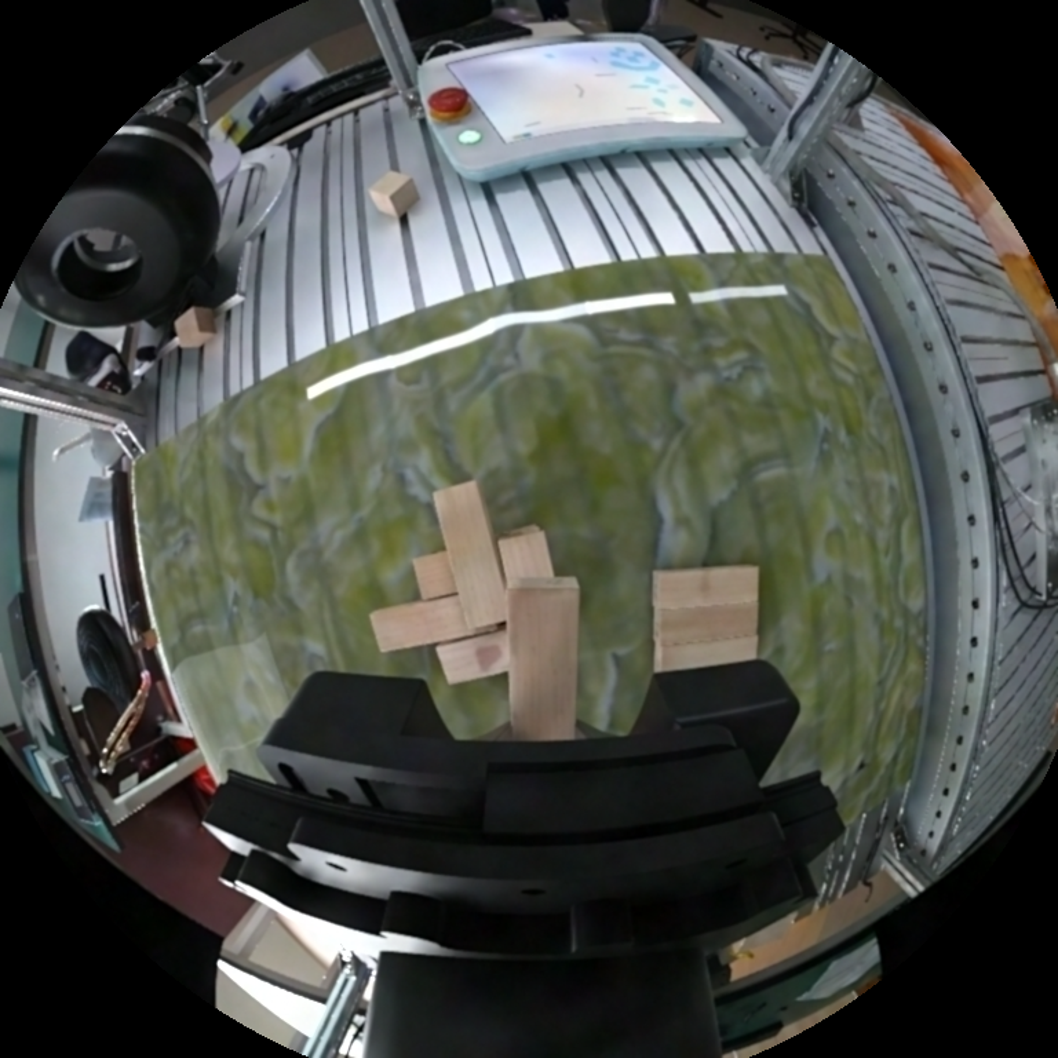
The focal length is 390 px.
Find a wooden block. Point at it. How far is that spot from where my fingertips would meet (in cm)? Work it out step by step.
Where the fingertips would meet: pixel (542, 728), depth: about 14.8 cm
Wooden block: pixel (553, 715), depth: about 13.3 cm
Forward = object depth - fingertip depth = 13.3 - 14.8 = -1.5 cm
Right of the fingertips: about 0.3 cm
Down from the fingertips: about -1.3 cm
Total distance = sqrt(forward^2 + right^2 + down^2) = sqrt((-1.5)^2 + 0.3^2 + (-1.3)^2) = 2.0 cm
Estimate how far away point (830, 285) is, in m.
0.247
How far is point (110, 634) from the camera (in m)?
0.549
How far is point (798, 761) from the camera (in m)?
0.252
